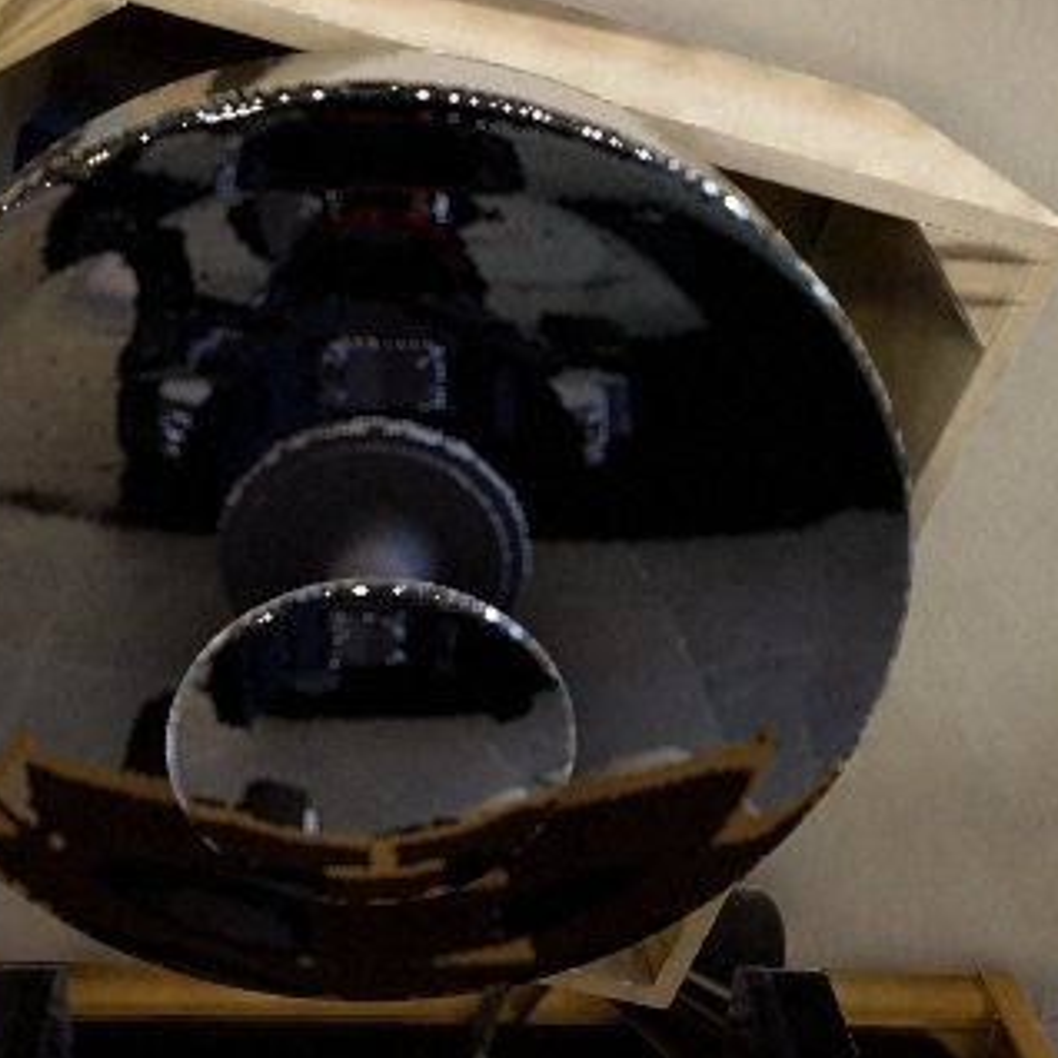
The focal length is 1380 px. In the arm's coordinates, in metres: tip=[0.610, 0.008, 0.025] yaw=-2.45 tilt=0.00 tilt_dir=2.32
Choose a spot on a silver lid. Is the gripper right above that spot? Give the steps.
Silver lid: at (374, 424)
Spot straight below the gripper: (393, 813)
Offset right in the picture ≈ -0.002 m
Offset up in the picture ≈ 0.033 m
Picture right, in the arm's axes = (cos(yaw), sin(yaw)) = (cos(-2.45), sin(-2.45)) = (-0.770, -0.638)
Picture up, in the arm's axes = (-sin(yaw), cos(yaw)) = (0.638, -0.770)
Move = offset right × picture right + offset up × picture up = -0.002 × (-0.770, -0.638) + 0.033 × (0.638, -0.770) = (0.023, -0.024) m
Target = tip + move = (0.610, 0.008) + (0.023, -0.024) = (0.633, -0.016) m
Distance to move = √(0.023² + (-0.024)²) = 0.033 m
Lined up (within 0.02 m)? 0.033 ≥ 0.02, so no
